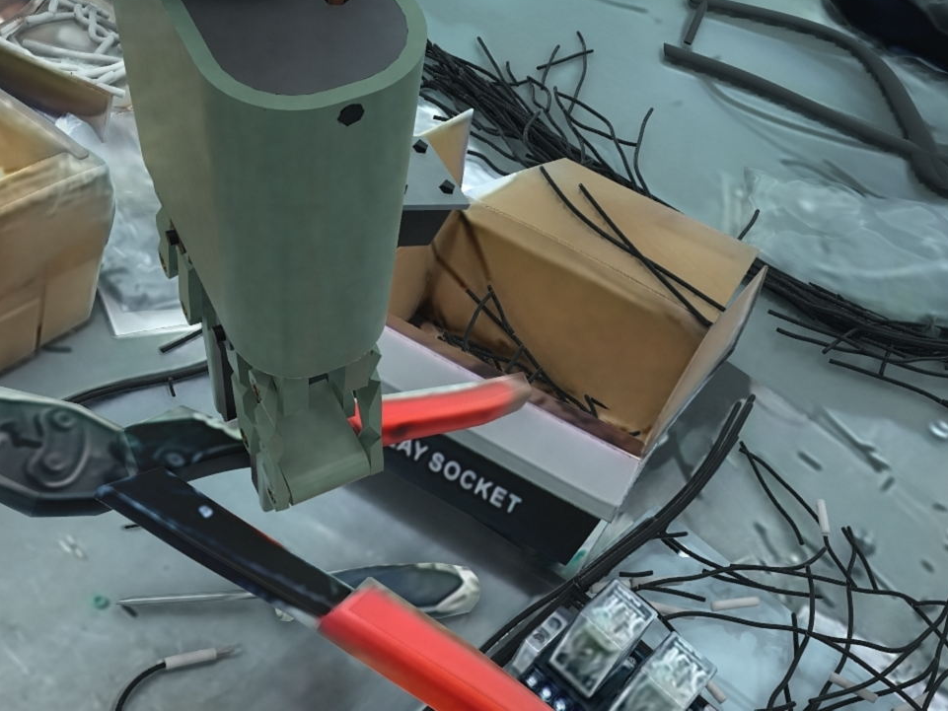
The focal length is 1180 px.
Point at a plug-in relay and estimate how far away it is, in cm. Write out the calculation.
Position in the image: (614, 622)
Opposite edges: (565, 678), (637, 595)
Apparent span = √((637 − 565)² + (678 − 595)²) = 110 px
Physical span ≈ 4.3 cm
Depth = focal length × physical span ÷ apparent span = 1180 × 4.3 ÷ 110 = 46.1 cm
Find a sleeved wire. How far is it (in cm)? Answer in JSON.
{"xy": [180, 660], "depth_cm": 47.1}
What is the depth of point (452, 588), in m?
0.515
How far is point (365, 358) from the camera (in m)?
0.294
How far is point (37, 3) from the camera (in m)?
0.799
